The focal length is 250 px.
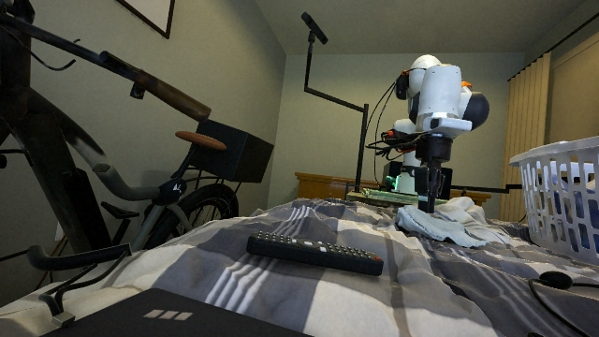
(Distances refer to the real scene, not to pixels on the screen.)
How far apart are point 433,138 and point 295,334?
51.5 cm

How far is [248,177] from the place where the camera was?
54.84 inches

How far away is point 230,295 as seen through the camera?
0.757ft

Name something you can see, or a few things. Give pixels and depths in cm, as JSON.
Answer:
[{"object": "black cable", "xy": [559, 277], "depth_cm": 29.1}, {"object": "small towel", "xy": [405, 215], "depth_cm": 52.8}, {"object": "white laundry basket", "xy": [591, 153], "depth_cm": 47.0}, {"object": "black tv remote", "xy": [364, 262], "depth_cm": 29.7}, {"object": "bike", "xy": [241, 159], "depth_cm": 125.3}]

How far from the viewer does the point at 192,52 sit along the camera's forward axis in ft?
5.408

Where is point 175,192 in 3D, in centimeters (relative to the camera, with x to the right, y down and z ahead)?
(-50.3, 9.7, 100.5)

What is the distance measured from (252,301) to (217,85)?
1984 millimetres

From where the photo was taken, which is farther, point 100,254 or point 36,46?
point 36,46

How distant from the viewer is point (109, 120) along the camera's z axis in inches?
46.25

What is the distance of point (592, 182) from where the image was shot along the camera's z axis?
1.976ft

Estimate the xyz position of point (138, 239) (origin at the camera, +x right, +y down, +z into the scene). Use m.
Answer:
(-0.642, 0.281, 0.985)

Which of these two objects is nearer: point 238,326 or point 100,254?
point 238,326

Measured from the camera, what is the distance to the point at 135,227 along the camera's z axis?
1.369 meters

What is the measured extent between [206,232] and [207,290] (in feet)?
0.393

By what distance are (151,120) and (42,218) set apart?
0.656 m

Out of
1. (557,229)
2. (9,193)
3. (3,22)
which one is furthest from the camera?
(9,193)

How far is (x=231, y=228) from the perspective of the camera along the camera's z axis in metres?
0.352

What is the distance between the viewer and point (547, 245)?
0.633m
